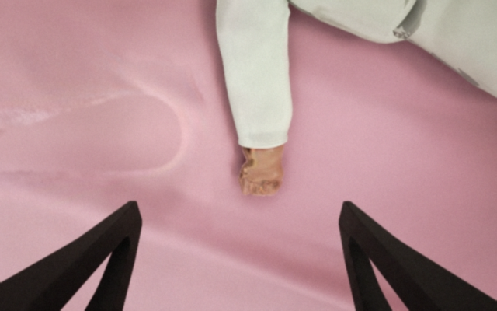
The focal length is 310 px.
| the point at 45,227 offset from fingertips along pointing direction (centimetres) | 15.1 |
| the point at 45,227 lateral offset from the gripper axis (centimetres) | left by 24.0 |
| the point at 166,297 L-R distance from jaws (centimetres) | left by 9.9 |
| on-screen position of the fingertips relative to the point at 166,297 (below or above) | above |
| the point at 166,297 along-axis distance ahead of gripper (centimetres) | 11.1 |
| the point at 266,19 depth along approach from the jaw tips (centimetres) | 14.1 |
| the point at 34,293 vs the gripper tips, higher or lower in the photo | lower |
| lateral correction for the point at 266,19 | right |
